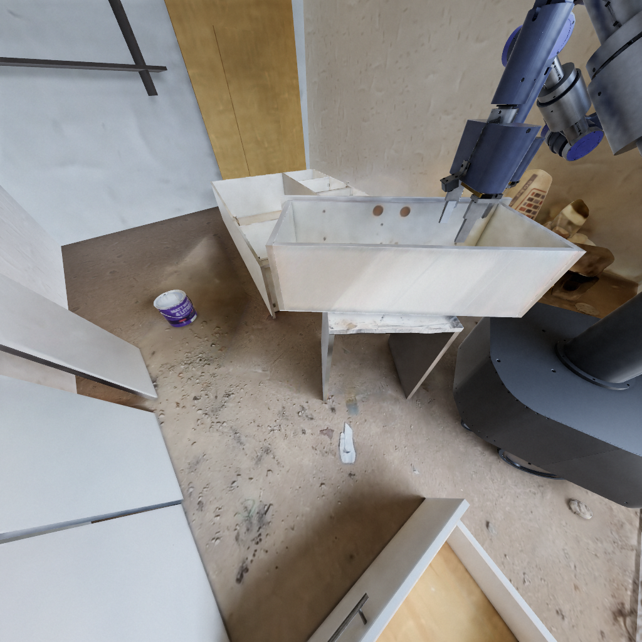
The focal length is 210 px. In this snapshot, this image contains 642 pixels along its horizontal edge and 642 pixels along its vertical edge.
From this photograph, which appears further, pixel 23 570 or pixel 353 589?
pixel 353 589

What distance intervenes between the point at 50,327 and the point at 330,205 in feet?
3.75

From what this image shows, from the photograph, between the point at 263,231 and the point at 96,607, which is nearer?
the point at 96,607

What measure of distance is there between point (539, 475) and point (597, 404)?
0.38 m

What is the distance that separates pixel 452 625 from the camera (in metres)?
0.57

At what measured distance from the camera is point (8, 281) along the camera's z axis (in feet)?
2.51

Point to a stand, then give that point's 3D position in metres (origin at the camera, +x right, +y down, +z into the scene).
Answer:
[409, 347], at (0.416, 0.125, 0.965)

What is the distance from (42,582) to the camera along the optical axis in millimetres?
386

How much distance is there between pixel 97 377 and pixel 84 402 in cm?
10.5

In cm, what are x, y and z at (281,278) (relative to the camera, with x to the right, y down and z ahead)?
(-11.3, -12.2, 58.4)

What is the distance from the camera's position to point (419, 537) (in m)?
0.58

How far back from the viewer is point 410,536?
61.8cm

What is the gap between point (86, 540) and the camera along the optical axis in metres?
0.48

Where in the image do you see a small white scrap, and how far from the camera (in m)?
[350,451], 0.874 m

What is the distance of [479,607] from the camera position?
591 mm

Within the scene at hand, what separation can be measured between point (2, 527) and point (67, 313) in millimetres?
858

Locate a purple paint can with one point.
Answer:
(176, 311)

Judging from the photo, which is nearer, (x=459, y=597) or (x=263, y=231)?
(x=459, y=597)

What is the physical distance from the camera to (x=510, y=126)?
0.29m

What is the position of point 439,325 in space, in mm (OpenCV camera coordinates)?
(365, 13, 632)

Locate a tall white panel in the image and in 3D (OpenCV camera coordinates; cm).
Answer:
[125, 368], at (-93.0, 22.8, 97.6)
